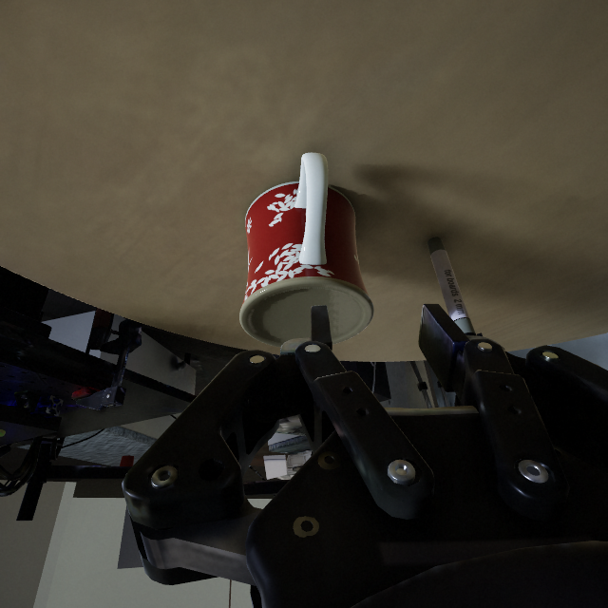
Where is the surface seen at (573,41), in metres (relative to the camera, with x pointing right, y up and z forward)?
(0.148, 0.145, 0.202)

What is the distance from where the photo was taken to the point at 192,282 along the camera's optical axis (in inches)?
14.56

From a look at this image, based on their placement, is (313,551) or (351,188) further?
(351,188)

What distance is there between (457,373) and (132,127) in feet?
0.765

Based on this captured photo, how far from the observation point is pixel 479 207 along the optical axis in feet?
0.997

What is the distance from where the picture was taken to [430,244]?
12.97 inches

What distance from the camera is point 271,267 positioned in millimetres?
237

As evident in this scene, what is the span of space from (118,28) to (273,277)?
0.150 metres

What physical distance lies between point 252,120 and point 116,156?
9.6cm

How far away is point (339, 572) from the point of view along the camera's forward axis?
0.060 m

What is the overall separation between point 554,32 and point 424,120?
0.075m

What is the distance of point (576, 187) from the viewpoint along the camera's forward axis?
0.291 m

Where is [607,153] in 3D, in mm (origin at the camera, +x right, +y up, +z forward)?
(220, 109, 265)

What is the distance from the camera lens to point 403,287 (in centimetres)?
39.8

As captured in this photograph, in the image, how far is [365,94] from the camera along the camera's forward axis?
0.220 metres

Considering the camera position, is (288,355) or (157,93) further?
(157,93)

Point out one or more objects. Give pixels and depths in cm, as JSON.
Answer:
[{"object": "marker", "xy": [450, 282], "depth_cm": 30.2}, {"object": "red mug", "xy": [318, 230], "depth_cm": 22.3}]

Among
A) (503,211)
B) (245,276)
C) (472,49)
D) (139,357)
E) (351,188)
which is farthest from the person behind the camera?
(139,357)
